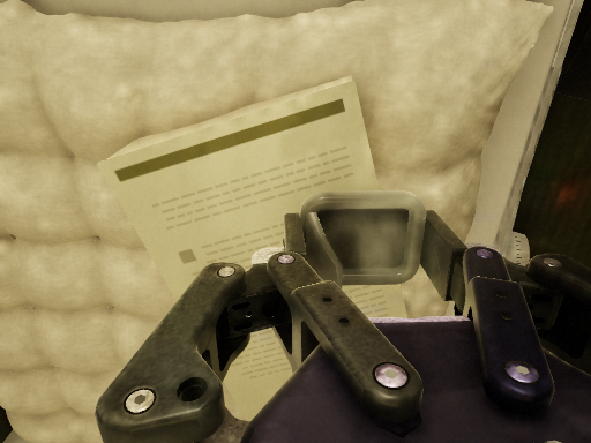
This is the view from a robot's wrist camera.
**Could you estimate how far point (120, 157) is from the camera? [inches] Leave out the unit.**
7.8

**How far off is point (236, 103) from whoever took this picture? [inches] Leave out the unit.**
8.5

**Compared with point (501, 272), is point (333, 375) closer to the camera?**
Yep.

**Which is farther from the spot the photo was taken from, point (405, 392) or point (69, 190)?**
point (69, 190)

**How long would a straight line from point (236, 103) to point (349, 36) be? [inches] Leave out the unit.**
2.7

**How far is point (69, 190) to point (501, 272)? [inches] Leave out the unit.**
10.2

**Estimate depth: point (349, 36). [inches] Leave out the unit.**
8.0

